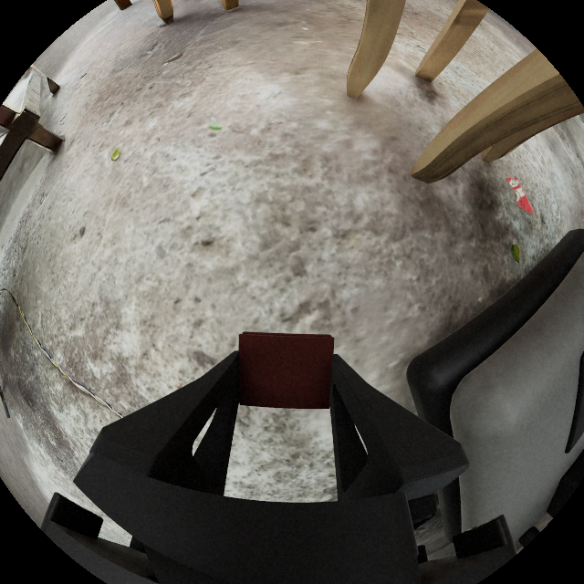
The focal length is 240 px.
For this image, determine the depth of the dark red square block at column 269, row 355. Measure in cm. 10.6 cm
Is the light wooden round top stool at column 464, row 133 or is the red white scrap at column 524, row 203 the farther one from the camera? the red white scrap
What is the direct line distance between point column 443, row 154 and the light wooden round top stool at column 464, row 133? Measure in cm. 4.7 cm
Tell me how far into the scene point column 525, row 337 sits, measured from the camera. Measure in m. 0.142 m
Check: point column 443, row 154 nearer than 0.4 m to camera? yes
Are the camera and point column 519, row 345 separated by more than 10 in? no
